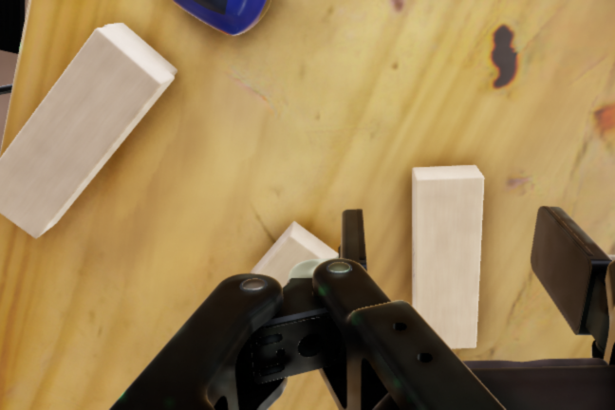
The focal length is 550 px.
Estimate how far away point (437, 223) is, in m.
0.206
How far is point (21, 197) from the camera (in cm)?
18.8
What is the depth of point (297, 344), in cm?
11.8
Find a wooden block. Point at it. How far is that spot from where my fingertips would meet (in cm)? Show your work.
Where the fingertips would meet: at (447, 231), depth ~ 17.1 cm
Wooden block: at (440, 280), depth ~ 21.5 cm
Forward = object depth - fingertip depth = 21.5 - 17.1 = 4.4 cm
Right of the fingertips ~ 0.6 cm
Down from the fingertips ~ 2.1 cm
Straight-line distance = sqrt(forward**2 + right**2 + down**2) = sqrt(4.4**2 + 0.6**2 + 2.1**2) = 4.9 cm
